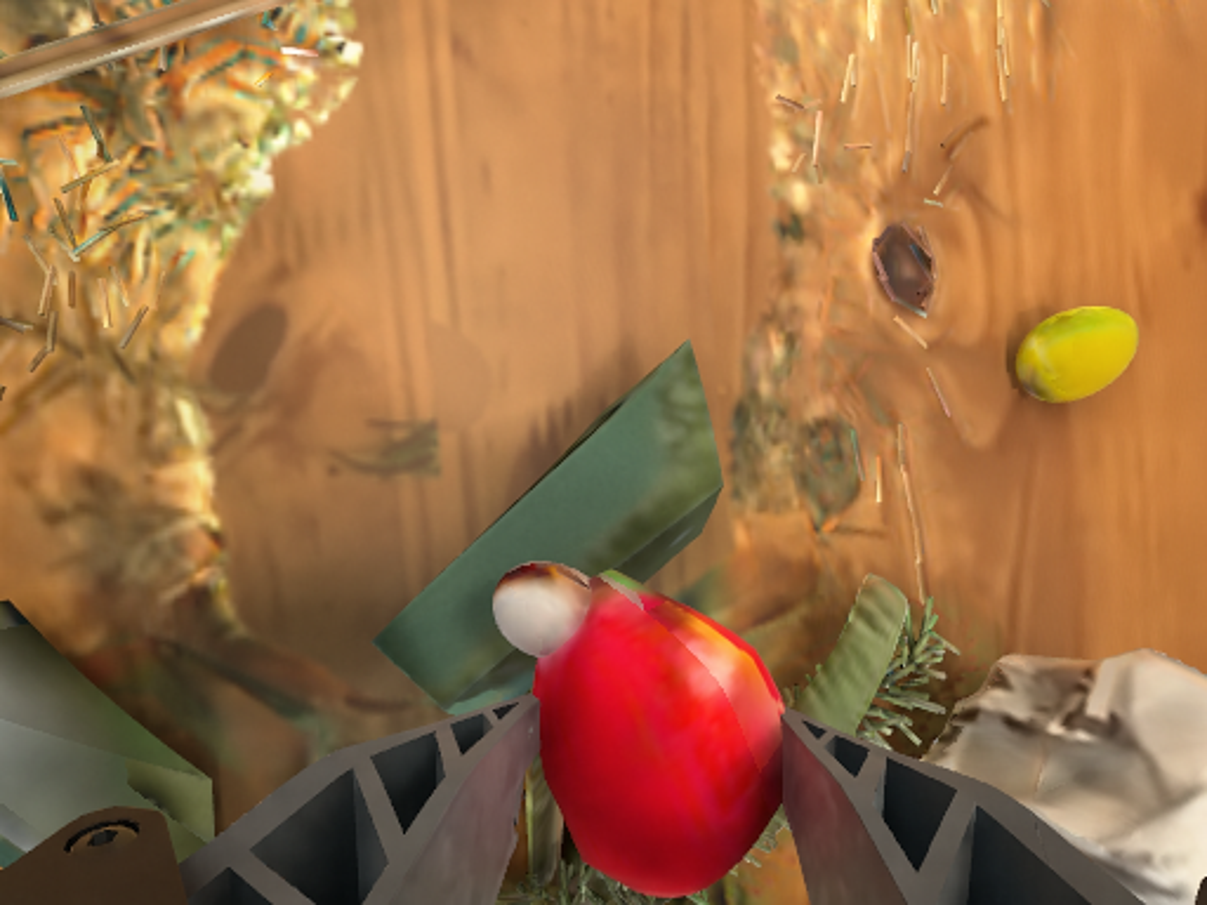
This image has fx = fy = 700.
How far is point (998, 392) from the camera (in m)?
0.20
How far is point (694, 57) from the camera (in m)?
0.18
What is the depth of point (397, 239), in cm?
16.2
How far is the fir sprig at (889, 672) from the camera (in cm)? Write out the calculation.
True span ≈ 3.1 cm
Opposite edges: (839, 636), (944, 713)
Span in the image = √((944 − 839)² + (713 − 636)²) = 130 px
Depth = focal length × true span ÷ span in the image = 700 × 3.1 ÷ 130 = 16.7 cm
